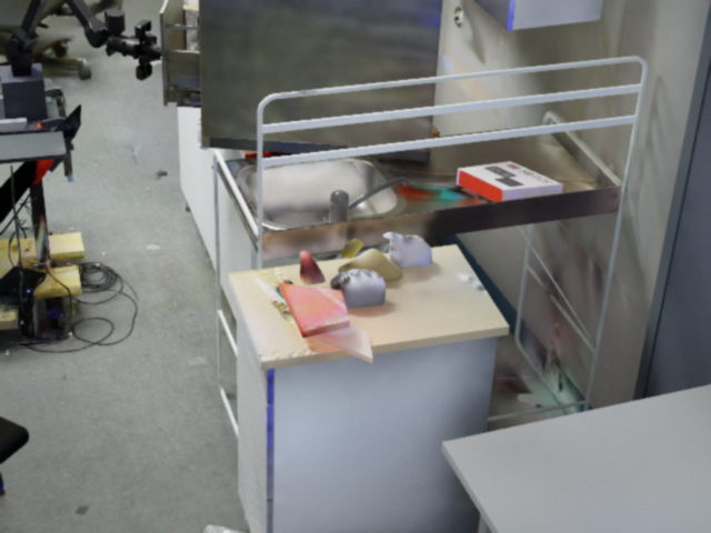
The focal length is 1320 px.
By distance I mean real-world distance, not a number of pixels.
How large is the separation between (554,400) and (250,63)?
159.2cm

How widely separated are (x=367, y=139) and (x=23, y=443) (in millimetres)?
1360

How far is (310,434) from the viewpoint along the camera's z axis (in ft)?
11.21

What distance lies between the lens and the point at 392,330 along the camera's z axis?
10.983 feet

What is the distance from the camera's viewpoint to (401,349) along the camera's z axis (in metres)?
3.32

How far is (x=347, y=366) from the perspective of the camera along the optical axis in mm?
3327

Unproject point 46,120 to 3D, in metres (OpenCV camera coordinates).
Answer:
(-1.051, -0.496, 4.500)

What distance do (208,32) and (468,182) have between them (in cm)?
88.8

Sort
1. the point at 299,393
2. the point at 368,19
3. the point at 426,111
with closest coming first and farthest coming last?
1. the point at 299,393
2. the point at 426,111
3. the point at 368,19

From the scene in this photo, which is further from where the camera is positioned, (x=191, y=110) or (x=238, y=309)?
(x=191, y=110)

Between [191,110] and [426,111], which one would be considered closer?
[426,111]

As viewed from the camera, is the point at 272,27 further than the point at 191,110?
No

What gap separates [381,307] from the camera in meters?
3.43

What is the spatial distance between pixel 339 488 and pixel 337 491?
0.01 m

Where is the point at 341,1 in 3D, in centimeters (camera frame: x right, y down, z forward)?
(-4.0, -76.6, 383.1)

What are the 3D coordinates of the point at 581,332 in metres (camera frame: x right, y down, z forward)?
(0.738, 0.216, 4.325)

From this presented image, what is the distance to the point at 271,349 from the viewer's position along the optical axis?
326.2 centimetres

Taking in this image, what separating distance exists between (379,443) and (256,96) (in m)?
1.17

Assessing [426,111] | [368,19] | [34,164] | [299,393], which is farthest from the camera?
[34,164]

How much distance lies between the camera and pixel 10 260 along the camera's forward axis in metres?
4.80

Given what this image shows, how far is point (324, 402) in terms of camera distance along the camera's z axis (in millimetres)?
3370

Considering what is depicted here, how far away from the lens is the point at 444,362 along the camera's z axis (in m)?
3.41

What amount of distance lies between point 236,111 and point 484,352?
1160 mm
